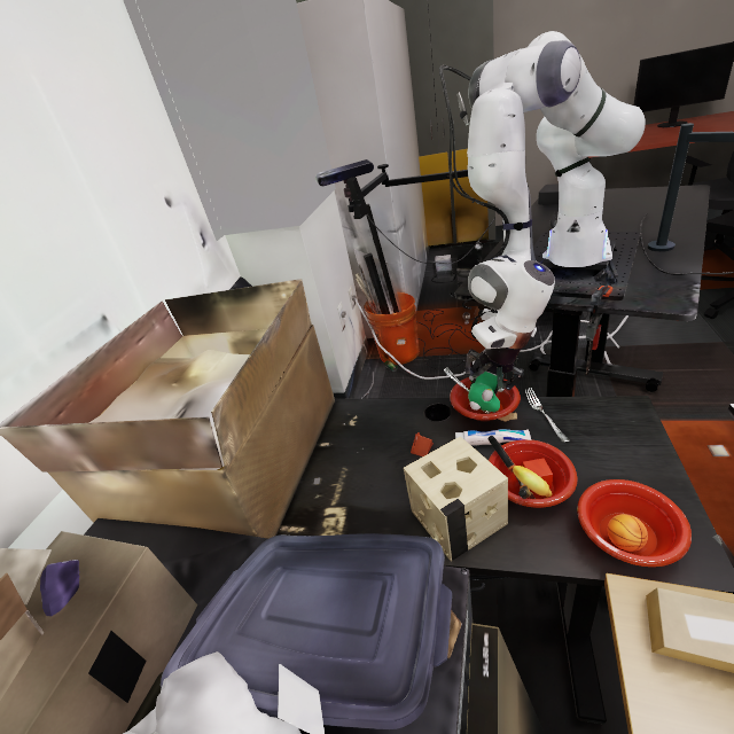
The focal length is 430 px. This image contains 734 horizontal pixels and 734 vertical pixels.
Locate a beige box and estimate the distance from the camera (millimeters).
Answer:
(695, 616), 615 millimeters

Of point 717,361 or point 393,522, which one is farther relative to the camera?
point 717,361

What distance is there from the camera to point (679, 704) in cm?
57.6

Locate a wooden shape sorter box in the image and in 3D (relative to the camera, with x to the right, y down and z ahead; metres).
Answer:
[446,493], at (0.175, 0.278, 0.938)

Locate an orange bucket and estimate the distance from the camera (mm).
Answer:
(389, 330), 2533 mm

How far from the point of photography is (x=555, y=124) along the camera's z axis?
3.269 feet

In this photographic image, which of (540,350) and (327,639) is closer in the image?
(327,639)

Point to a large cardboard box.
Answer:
(270, 447)

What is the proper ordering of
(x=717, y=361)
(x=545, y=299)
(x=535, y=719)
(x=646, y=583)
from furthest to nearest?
(x=717, y=361) > (x=535, y=719) > (x=545, y=299) > (x=646, y=583)

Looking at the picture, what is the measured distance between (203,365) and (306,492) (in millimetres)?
405

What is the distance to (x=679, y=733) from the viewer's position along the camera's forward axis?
0.553 m

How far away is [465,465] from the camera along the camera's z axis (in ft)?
2.883

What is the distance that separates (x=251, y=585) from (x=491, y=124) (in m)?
0.922

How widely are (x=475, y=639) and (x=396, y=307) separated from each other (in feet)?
6.434

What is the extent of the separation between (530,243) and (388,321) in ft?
5.071

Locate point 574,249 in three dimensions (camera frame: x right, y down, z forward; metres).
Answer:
(0.577, -0.328, 1.191)

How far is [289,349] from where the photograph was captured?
99.4 centimetres

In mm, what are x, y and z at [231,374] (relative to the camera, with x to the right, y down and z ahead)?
(-322, 18, 1012)

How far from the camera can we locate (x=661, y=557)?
70.8 centimetres

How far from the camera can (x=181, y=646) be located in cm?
61.8

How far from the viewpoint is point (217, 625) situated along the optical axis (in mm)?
648
